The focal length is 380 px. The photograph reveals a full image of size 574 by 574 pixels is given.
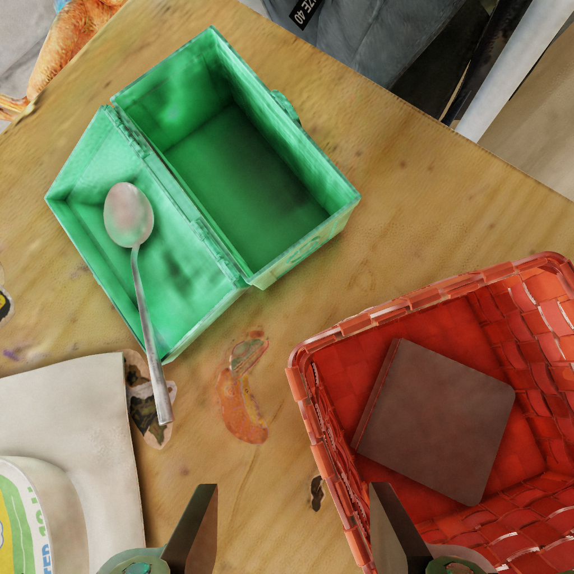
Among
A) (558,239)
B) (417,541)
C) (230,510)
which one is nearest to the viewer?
(417,541)

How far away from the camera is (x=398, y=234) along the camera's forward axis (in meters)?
0.257

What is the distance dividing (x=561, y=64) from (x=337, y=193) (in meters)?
1.628

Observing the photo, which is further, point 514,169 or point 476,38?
point 476,38

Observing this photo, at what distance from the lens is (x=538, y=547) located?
6.60 inches

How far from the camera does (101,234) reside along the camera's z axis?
0.830ft

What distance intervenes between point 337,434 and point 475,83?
530 millimetres

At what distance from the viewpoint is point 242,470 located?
0.231 meters

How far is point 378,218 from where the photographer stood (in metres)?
0.259

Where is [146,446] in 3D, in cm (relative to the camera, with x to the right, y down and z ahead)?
(-8.8, 10.0, 23.7)

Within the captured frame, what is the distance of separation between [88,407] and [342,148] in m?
0.241

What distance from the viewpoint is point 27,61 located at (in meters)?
0.922

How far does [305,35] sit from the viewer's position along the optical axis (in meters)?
0.492

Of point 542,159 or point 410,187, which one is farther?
point 542,159

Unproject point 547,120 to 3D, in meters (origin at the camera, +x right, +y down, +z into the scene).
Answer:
(0.892, -0.570, 1.292)

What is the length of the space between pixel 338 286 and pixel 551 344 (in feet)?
0.392

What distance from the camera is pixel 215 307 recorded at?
0.649ft
